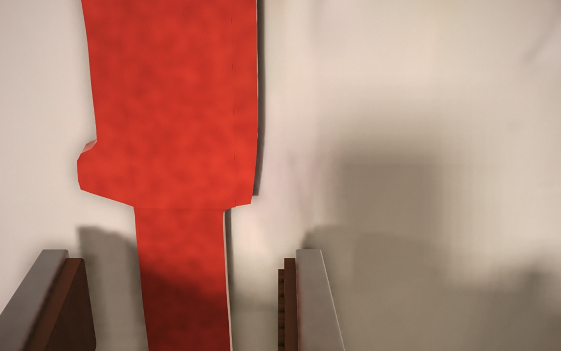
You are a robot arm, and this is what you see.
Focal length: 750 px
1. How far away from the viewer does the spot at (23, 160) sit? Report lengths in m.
0.136 meters
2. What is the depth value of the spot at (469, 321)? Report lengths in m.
0.153 meters
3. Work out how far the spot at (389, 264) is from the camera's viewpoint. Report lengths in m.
0.146 meters
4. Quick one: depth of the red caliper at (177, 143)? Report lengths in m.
0.129 meters
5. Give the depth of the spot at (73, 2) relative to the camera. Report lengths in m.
0.122 meters
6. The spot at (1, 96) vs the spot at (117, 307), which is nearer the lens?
The spot at (1, 96)
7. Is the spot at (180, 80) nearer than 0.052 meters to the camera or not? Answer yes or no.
No
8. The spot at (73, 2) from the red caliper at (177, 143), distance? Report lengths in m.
0.028 meters
